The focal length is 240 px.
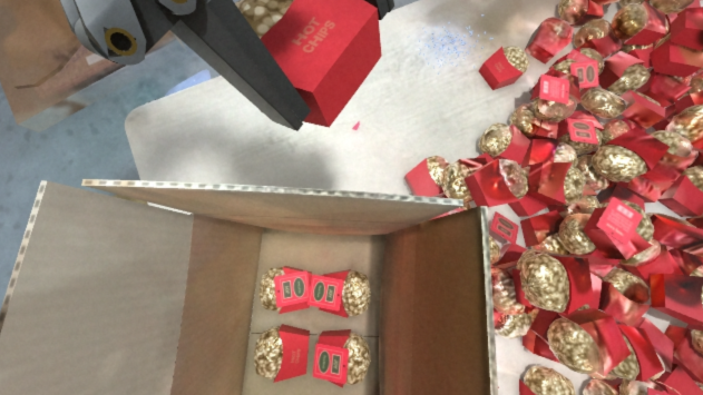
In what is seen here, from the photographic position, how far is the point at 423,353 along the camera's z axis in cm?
21.7

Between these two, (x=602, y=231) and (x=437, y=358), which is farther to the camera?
(x=602, y=231)

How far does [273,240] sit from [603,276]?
0.605m

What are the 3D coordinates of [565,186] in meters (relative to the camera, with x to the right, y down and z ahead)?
(0.374, -0.019, 0.425)

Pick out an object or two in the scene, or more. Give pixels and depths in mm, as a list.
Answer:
- loose tag (557,89): 450 mm

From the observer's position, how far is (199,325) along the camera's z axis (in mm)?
282

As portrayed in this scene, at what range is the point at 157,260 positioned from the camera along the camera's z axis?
22.5 cm

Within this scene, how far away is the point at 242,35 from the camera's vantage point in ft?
0.280

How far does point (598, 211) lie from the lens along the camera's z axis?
39.9cm

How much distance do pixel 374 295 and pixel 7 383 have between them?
0.398m

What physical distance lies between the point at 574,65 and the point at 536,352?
539 mm

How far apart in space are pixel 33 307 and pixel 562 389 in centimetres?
62.8

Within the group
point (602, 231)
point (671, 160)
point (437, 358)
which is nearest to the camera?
point (437, 358)

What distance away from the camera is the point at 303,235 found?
469 mm

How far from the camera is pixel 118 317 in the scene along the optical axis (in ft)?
0.628

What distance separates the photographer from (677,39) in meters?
0.476

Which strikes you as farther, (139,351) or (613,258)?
(613,258)

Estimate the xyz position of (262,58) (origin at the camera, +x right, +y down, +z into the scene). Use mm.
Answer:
(-34, -53, 93)
